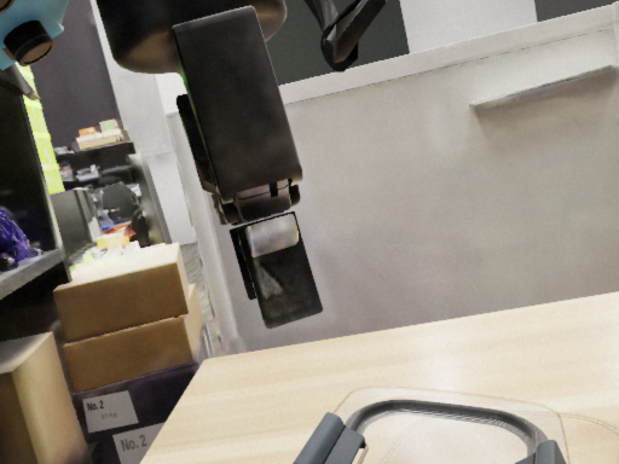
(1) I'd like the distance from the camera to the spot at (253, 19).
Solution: The depth is 0.20 m.
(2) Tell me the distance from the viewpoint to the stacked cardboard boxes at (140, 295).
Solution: 1.22 m, roughly.
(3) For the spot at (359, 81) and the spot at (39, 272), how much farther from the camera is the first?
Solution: Roughly 0.43 m.
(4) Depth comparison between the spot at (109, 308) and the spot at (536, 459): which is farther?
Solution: The spot at (109, 308) is deeper.
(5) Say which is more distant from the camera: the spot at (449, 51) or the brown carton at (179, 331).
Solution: The spot at (449, 51) lies farther out.
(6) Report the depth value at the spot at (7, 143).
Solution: 1.20 m, roughly.
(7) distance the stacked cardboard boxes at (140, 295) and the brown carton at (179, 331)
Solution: Roughly 0.10 m.
